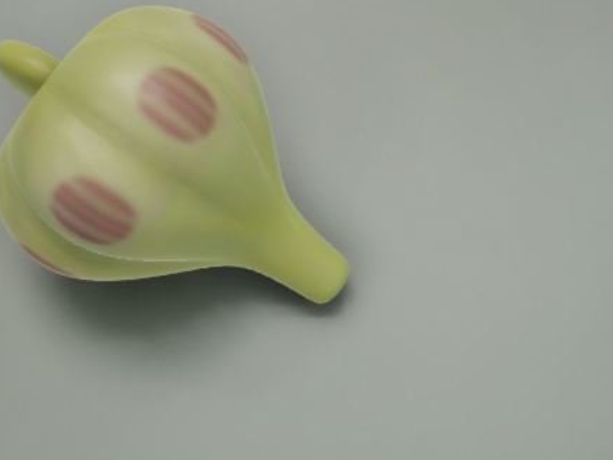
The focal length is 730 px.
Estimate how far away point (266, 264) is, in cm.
16.4
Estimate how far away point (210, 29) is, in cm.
14.5
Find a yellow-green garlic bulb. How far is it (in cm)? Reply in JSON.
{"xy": [183, 172], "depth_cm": 13.4}
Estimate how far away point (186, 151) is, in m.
0.132
